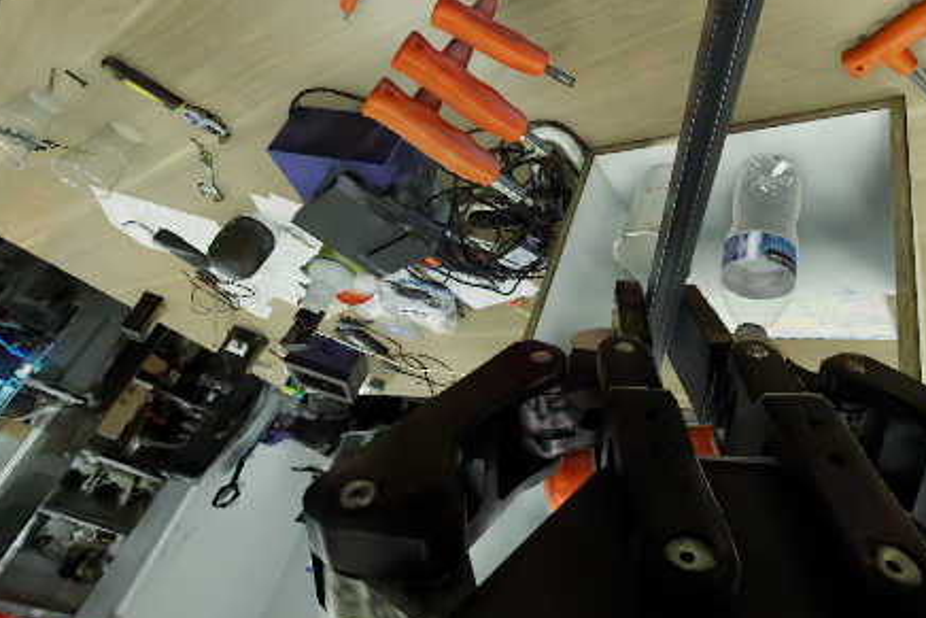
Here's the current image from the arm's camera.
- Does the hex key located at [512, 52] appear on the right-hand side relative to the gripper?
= no
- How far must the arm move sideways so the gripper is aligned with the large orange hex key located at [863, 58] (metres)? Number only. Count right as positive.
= +0.217
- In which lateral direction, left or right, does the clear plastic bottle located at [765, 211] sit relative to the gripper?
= right
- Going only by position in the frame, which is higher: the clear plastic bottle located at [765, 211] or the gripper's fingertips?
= the clear plastic bottle located at [765, 211]
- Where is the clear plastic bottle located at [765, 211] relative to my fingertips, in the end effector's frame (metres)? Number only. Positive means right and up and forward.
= +0.166, -0.079, +0.369
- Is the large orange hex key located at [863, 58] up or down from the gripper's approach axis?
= up
